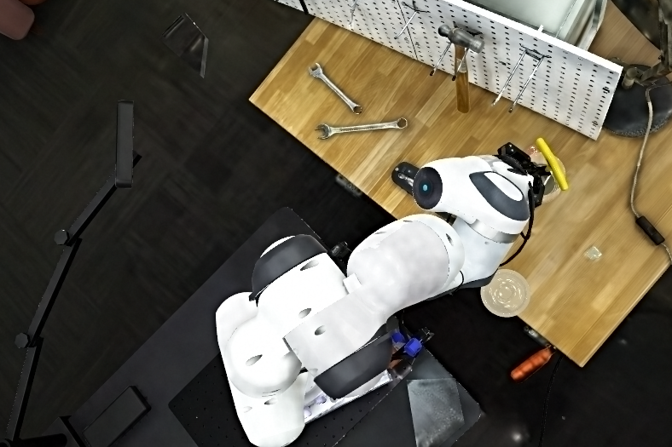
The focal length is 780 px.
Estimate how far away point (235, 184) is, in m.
2.613
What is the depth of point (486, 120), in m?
1.653
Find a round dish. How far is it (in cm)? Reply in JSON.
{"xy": [516, 295], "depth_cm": 155.0}
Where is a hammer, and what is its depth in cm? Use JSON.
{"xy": [457, 38], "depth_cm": 134.1}
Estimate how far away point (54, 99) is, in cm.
291.8
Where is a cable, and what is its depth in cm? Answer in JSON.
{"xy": [641, 224], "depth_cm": 150.1}
